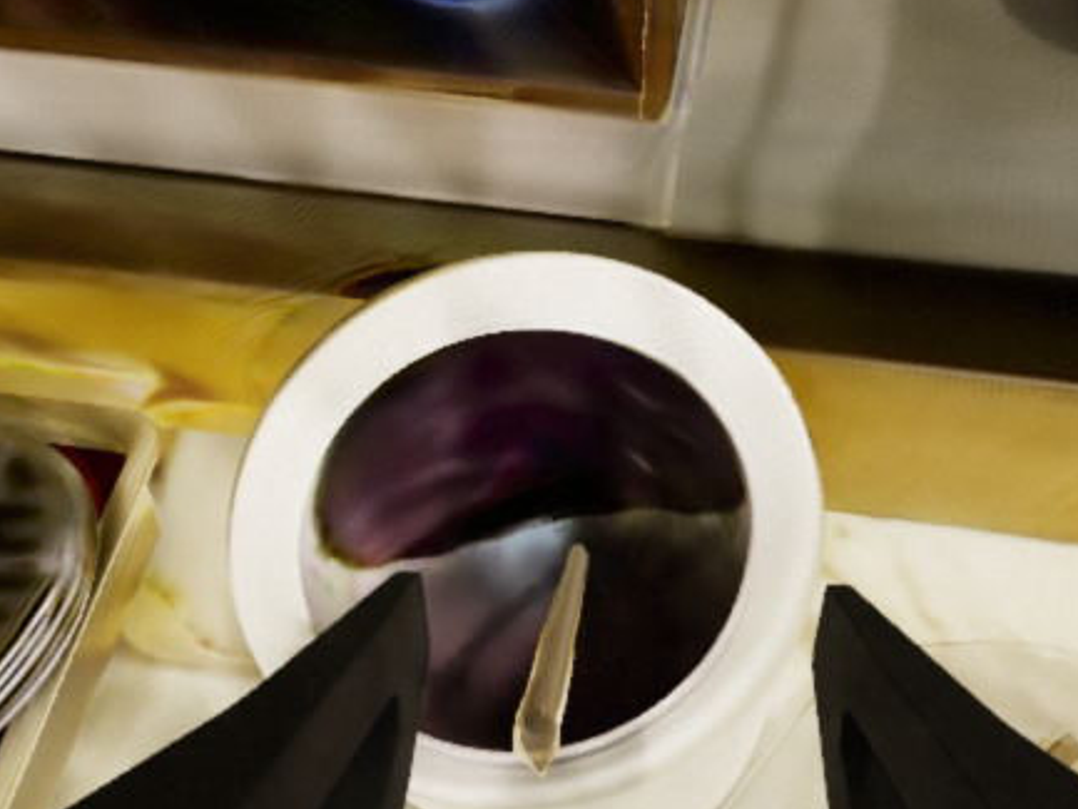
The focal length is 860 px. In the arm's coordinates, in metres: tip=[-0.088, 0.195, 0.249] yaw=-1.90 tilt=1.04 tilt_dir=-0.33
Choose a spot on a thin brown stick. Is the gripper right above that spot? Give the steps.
Thin brown stick: at (534, 720)
Spot straight below the gripper: (614, 770)
Offset right in the image: about -0.013 m
Offset up in the image: about -0.008 m, ignoring height (the point only appears above the landing spot because of the viewpoint)
Image right, in the arm's axes = (cos(yaw), sin(yaw)) = (cos(-1.90), sin(-1.90)) = (-0.323, -0.946)
Image up, in the arm's axes = (-sin(yaw), cos(yaw)) = (0.946, -0.323)
Move = offset right * image right + offset up * image up = -0.013 * (-0.323, -0.946) + (-0.008) * (0.946, -0.323) = (-0.003, 0.015) m
Target = tip + move = (-0.088, 0.195) + (-0.003, 0.015) = (-0.091, 0.210) m
Length of the move = sqrt((-0.003)^2 + 0.015^2) = 0.015 m
Lined up (within 0.02 m)? 0.015 < 0.02, so yes
